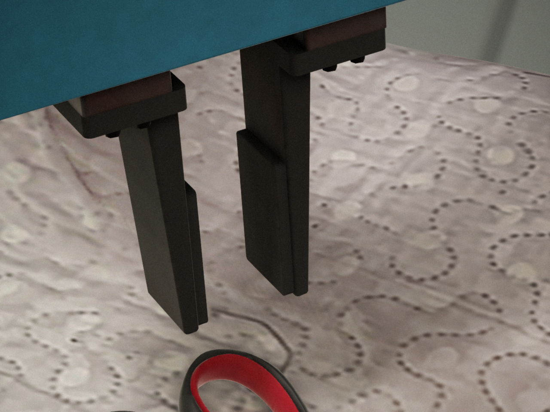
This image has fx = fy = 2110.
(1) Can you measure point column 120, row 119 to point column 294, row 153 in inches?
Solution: 2.2 inches
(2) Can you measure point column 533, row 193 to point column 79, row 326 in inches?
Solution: 5.9 inches
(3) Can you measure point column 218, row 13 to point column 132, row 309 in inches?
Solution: 6.2 inches
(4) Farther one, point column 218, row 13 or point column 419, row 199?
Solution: point column 419, row 199
